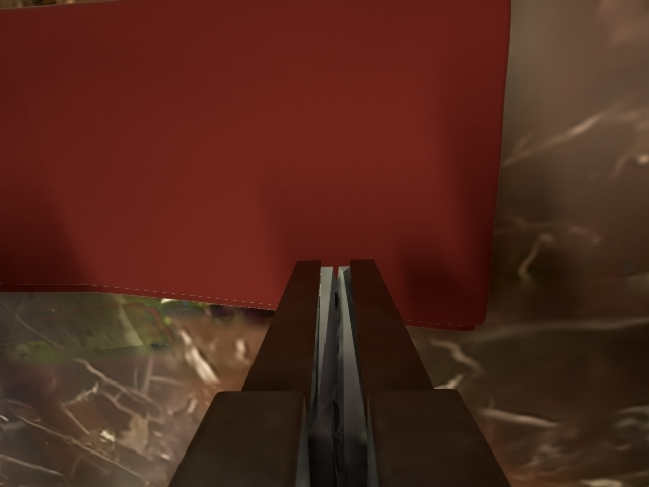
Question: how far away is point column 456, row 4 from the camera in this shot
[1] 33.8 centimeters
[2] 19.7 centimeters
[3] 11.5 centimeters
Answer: [3] 11.5 centimeters

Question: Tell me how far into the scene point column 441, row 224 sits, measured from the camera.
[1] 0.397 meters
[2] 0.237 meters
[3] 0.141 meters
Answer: [3] 0.141 meters

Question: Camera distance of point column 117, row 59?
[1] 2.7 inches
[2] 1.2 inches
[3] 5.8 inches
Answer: [3] 5.8 inches

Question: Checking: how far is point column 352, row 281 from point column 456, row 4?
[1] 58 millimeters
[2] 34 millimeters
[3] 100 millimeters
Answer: [3] 100 millimeters

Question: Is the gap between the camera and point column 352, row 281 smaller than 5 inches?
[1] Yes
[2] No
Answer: [1] Yes

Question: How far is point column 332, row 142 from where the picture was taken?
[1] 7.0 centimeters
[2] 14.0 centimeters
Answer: [2] 14.0 centimeters

